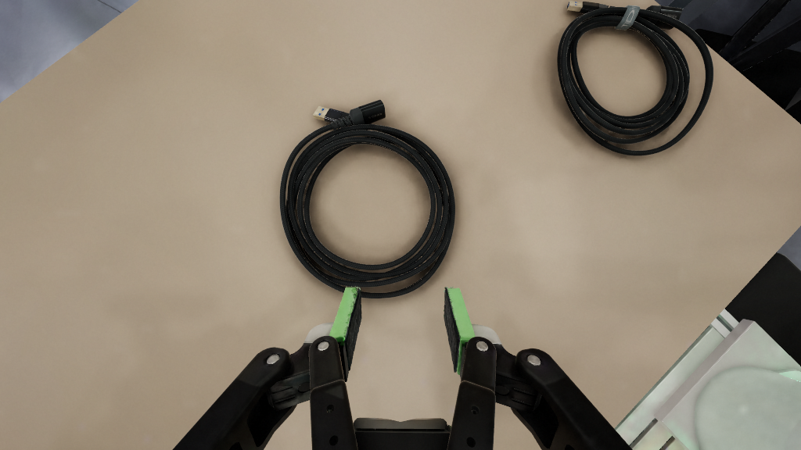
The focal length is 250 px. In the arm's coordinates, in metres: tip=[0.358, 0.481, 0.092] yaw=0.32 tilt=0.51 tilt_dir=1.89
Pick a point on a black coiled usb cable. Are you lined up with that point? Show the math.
Black coiled usb cable: pixel (679, 82)
Where the gripper would land: (402, 285)
Offset right in the picture ≈ 0.262 m
Offset up in the picture ≈ 0.191 m
Picture right, in the arm's axes = (cos(yaw), sin(yaw)) = (cos(0.32), sin(0.32)) = (0.949, 0.315)
Picture up, in the arm's axes = (-sin(yaw), cos(yaw)) = (-0.315, 0.949)
Move = offset right · picture right + offset up · picture up = 0.262 · (0.949, 0.315) + 0.191 · (-0.315, 0.949) = (0.188, 0.264) m
Goal = tip + move = (0.358, 0.481) + (0.188, 0.264) = (0.546, 0.745) m
Distance to move = √(0.188² + 0.264²) = 0.324 m
Lined up (within 0.02 m)? 0.324 ≥ 0.02, so no
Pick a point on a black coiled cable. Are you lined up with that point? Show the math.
Black coiled cable: pixel (368, 115)
Where the gripper would land: (402, 285)
Offset right in the picture ≈ -0.031 m
Offset up in the picture ≈ 0.149 m
Picture right, in the arm's axes = (cos(yaw), sin(yaw)) = (cos(0.32), sin(0.32)) = (0.949, 0.315)
Picture up, in the arm's axes = (-sin(yaw), cos(yaw)) = (-0.315, 0.949)
Move = offset right · picture right + offset up · picture up = -0.031 · (0.949, 0.315) + 0.149 · (-0.315, 0.949) = (-0.076, 0.132) m
Goal = tip + move = (0.358, 0.481) + (-0.076, 0.132) = (0.282, 0.613) m
Distance to move = √((-0.076)² + 0.132²) = 0.152 m
Lined up (within 0.02 m)? 0.152 ≥ 0.02, so no
